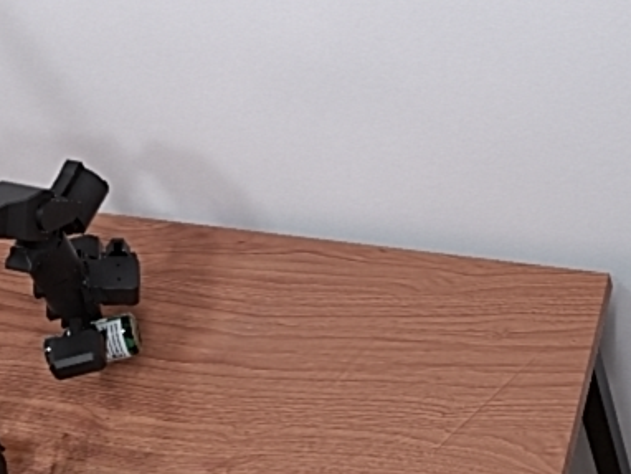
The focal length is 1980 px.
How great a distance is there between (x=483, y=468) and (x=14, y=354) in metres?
0.605

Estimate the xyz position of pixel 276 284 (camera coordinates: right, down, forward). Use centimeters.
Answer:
(-4.5, 5.6, 230.9)

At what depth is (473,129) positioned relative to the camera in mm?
2085

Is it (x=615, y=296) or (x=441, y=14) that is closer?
(x=441, y=14)

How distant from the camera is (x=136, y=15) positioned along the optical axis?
6.986ft

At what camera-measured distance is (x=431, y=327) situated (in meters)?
2.209

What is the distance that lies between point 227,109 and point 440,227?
27.4 cm

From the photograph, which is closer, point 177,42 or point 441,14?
point 441,14

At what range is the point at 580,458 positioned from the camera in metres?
2.530

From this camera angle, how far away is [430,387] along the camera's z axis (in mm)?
2157

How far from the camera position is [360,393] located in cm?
217.6

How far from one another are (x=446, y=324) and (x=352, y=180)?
192mm

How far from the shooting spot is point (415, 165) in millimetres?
2169

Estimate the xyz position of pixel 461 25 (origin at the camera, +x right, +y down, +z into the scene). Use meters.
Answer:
(0.144, -0.209, 1.963)

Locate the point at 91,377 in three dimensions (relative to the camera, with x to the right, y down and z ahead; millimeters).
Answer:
(-259, 162, 2290)

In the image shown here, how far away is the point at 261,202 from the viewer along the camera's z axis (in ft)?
7.633

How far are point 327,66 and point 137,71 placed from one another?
0.244 m

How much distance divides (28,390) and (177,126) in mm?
354

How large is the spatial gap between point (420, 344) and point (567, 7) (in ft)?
1.549

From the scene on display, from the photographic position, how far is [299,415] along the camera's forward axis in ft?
7.146
